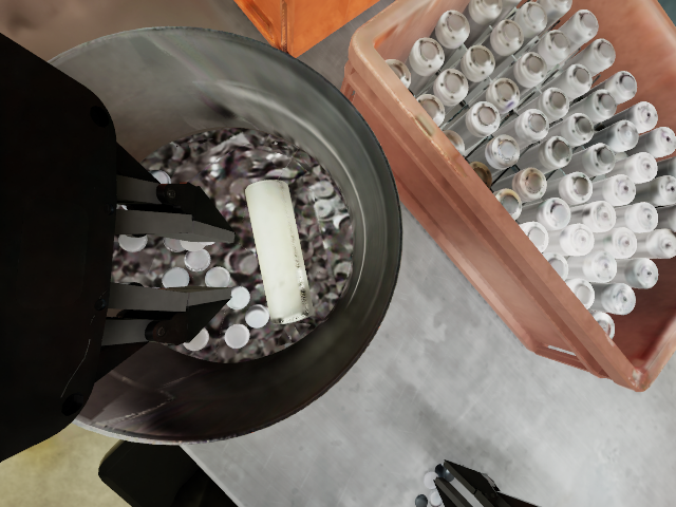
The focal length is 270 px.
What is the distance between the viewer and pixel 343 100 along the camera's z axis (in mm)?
157

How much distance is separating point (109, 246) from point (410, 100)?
228 mm

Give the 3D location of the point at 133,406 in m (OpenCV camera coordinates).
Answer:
(-0.109, 0.081, 0.146)

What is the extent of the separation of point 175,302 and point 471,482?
0.363 meters

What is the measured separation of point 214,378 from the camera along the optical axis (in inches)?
7.60

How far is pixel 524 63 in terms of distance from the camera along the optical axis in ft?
0.935

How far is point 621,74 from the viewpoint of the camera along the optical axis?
1.013 ft

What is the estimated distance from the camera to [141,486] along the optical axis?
0.761 meters

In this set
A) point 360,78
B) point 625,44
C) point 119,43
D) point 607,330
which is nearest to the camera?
point 119,43

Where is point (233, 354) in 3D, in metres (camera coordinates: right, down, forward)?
(-0.085, 0.083, 0.224)

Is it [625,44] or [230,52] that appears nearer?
[230,52]

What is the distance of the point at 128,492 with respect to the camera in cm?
75.4

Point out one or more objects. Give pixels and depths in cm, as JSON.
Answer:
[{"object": "cream rod", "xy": [284, 271], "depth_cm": 20.1}, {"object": "dark grey bucket", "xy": [282, 91], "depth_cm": 18.2}]

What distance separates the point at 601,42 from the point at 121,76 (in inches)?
18.28

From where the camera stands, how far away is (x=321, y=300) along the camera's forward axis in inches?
9.51

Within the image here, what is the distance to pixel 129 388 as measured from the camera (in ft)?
0.517

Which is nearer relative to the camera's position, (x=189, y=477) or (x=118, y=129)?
(x=118, y=129)

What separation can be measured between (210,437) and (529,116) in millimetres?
378
